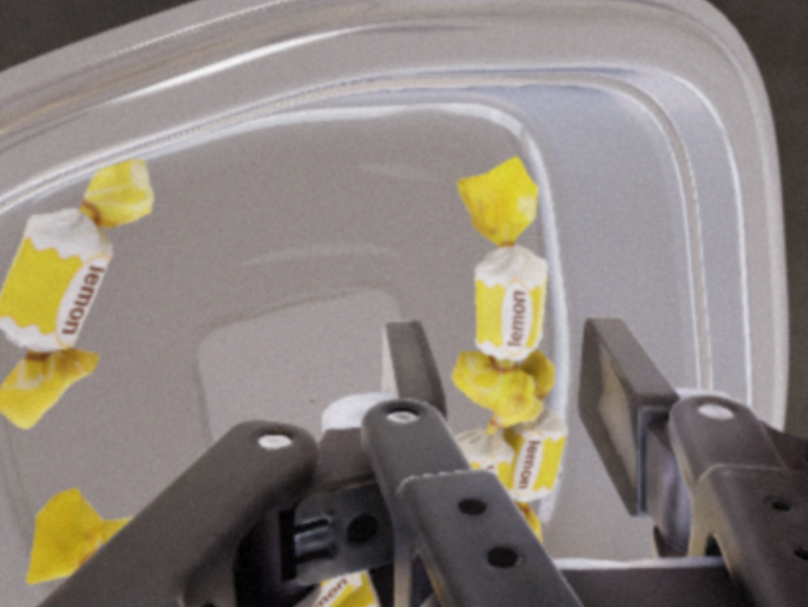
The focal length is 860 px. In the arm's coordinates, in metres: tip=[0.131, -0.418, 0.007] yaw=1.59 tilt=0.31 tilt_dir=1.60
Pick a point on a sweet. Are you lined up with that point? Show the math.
Sweet: pixel (486, 198)
Where the gripper would land: (437, 309)
Error right in the picture ≈ 0.007 m
Error up in the picture ≈ 0.028 m
Picture right, in the arm's axes = (cos(yaw), sin(yaw)) = (cos(1.59), sin(1.59)) = (-0.019, 1.000)
Picture up, in the arm's axes = (-sin(yaw), cos(yaw)) = (-1.000, -0.019)
Move = error right × picture right + error up × picture up = 0.007 × (-0.019, 1.000) + 0.028 × (-1.000, -0.019) = (-0.028, 0.006) m
Target = tip + move = (0.131, -0.418) + (-0.028, 0.006) = (0.103, -0.412) m
Length of the move = √((-0.028)² + 0.006²) = 0.029 m
Lined up (within 0.02 m)? 0.029 ≥ 0.02, so no
